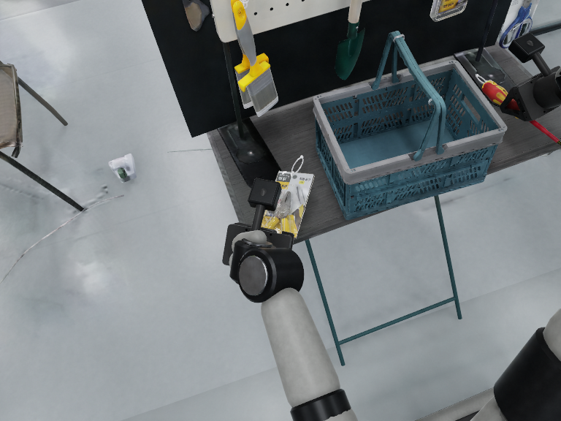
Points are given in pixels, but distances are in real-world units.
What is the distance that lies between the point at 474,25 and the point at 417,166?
48.1 cm

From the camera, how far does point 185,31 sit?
2.813 feet

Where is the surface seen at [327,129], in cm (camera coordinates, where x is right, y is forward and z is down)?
(8.5, 86.7, -14.8)

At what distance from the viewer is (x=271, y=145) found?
1054 mm

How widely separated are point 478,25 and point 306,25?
44.0 centimetres

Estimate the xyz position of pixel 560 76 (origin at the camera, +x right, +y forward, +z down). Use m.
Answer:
(0.436, 0.743, -0.208)

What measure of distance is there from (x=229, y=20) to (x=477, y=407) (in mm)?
1082

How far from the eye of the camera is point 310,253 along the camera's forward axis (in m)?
1.365

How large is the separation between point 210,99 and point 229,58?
0.143 meters

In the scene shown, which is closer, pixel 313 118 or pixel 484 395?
pixel 313 118

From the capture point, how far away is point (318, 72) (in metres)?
1.071

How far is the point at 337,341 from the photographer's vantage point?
1.456 meters

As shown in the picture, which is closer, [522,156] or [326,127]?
[326,127]

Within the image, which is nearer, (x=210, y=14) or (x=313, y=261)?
(x=210, y=14)

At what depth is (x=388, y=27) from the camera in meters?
1.029

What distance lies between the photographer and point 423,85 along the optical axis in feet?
2.487

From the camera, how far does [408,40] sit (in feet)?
3.545
